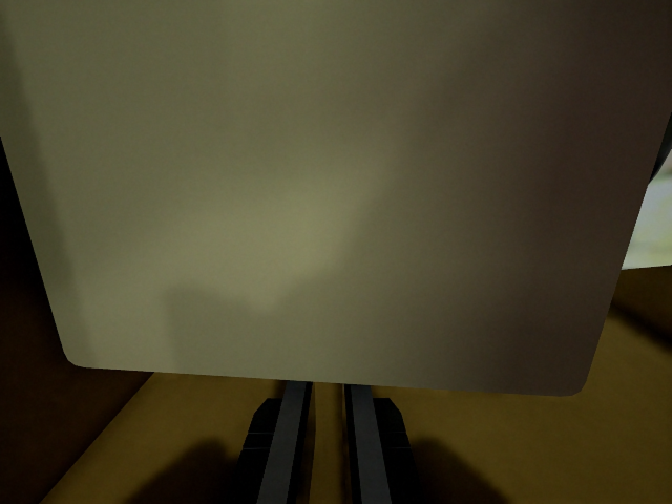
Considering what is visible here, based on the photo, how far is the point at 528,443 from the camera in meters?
0.096

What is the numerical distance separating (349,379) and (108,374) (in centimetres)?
7.4

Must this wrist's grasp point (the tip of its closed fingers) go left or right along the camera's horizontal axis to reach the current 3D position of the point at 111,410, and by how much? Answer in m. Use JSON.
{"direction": "left", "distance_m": 0.066}

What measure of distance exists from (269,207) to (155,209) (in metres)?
0.023

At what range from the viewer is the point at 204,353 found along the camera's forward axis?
0.078 meters

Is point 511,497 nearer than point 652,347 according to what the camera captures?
Yes

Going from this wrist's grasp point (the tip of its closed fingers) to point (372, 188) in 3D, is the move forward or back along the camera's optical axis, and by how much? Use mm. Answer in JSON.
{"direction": "back", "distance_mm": 23}

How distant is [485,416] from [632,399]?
54 millimetres

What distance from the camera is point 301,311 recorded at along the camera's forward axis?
7.3 cm

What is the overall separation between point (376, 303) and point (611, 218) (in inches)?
1.85

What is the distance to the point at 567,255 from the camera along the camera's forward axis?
6.5 cm

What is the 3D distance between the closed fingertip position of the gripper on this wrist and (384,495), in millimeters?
30

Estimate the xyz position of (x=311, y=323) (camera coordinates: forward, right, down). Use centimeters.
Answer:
(7.3, -0.5, 1.6)

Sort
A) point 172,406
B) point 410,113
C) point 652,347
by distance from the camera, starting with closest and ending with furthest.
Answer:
1. point 410,113
2. point 172,406
3. point 652,347

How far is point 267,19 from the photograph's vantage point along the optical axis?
0.055 m

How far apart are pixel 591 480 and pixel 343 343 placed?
76 mm

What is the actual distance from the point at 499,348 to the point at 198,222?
0.227 feet

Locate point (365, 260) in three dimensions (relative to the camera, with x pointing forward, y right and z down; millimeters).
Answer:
(68, 6, 2)

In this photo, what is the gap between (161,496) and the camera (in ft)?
0.264

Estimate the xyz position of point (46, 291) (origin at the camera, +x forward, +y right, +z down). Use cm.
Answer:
(7.5, -6.6, 0.9)

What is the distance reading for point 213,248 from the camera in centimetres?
6.9

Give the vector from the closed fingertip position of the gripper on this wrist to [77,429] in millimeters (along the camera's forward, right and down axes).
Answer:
(3, -67, 3)

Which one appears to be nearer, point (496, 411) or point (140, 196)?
point (140, 196)

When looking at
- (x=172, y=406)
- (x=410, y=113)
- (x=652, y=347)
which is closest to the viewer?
(x=410, y=113)

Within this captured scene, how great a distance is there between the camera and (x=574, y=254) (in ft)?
0.212

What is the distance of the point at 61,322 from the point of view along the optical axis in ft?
0.255

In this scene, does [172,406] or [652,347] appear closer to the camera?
[172,406]
